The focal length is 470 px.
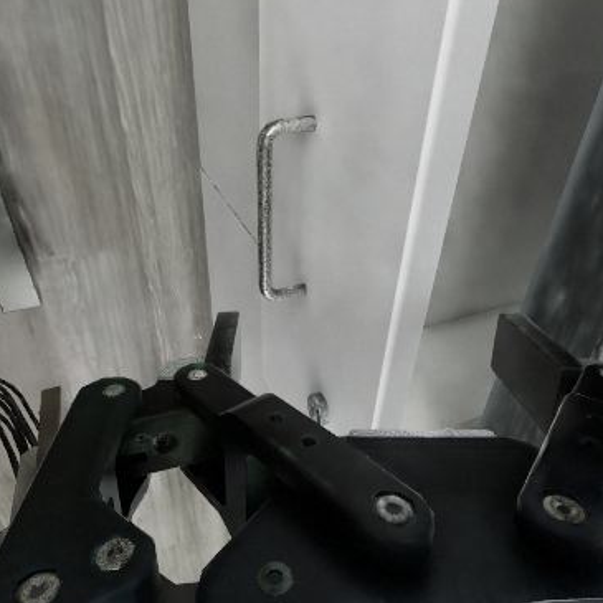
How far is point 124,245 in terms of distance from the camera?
99.3 centimetres

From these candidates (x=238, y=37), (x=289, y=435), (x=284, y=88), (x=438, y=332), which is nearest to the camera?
(x=289, y=435)

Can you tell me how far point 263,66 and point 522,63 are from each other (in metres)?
0.183

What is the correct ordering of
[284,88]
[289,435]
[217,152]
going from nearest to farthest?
1. [289,435]
2. [284,88]
3. [217,152]

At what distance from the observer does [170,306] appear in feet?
3.715

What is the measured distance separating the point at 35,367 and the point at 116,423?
3.754 ft

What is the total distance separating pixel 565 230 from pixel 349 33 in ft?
0.395

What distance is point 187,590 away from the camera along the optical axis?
2.88 inches

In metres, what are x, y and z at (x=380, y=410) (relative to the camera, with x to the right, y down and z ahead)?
(0.038, 0.053, 0.240)

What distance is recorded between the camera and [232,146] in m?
0.647

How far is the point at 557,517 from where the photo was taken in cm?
7.3

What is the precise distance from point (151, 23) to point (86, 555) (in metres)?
0.918

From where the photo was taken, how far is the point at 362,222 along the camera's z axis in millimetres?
207

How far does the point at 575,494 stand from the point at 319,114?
19.1cm

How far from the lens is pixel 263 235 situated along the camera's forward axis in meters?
0.250

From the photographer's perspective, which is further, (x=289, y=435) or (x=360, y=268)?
(x=360, y=268)

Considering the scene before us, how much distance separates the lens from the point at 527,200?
1.325 ft

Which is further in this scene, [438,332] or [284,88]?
[438,332]

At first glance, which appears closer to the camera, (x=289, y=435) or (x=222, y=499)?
(x=289, y=435)

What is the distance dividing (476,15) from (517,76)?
8.71 inches

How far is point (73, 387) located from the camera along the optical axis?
114.6cm

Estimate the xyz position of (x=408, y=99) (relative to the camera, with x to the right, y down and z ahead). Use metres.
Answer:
(0.037, -0.070, 0.160)

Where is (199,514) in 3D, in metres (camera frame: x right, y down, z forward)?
(-0.366, 0.740, 1.669)
